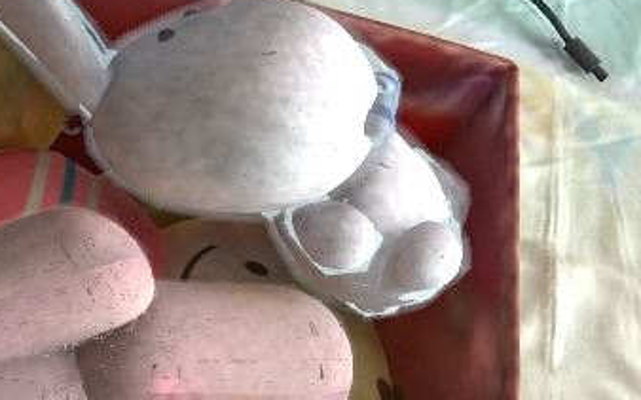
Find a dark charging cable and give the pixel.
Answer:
(588, 59)

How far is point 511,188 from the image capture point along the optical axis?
0.877 ft

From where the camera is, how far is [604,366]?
0.407 m

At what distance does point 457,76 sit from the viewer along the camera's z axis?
29.9 centimetres

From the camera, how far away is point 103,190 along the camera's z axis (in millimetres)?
266

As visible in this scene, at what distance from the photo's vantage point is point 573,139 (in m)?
0.474

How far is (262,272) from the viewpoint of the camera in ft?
0.880

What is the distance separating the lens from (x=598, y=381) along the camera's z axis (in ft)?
1.319

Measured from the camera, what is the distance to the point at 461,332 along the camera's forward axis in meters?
0.268

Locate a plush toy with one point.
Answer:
[268, 145]
